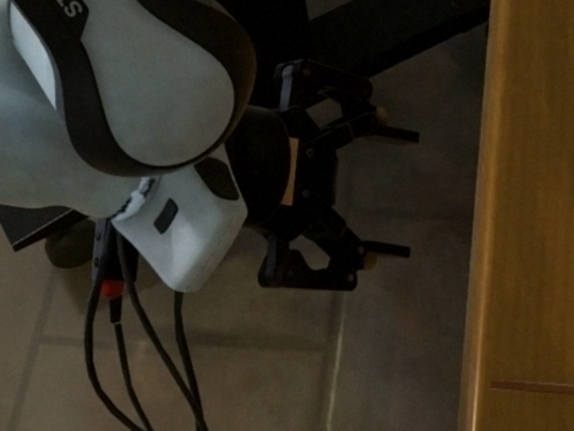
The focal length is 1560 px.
Operator: i need the depth for the point at (421, 419)
[a] 1.48m
[b] 4.86m
[c] 2.69m
[d] 8.78m
Robot: a
Operator: How much distance separates the camera from the point at (491, 208)?
[a] 0.58m
[b] 1.24m
Robot: a
Operator: Next, the distance between the point at (452, 359) and the point at (491, 208).
[a] 0.49m
[b] 0.95m
Robot: b
Operator: What's the camera's distance to the point at (430, 312)?
[a] 2.71m
[b] 0.88m
[c] 1.54m
[d] 4.76m
Robot: c
Operator: What's the straight distance from the point at (421, 419) over to the point at (430, 312)?
[a] 0.08m
[b] 0.12m
Robot: b
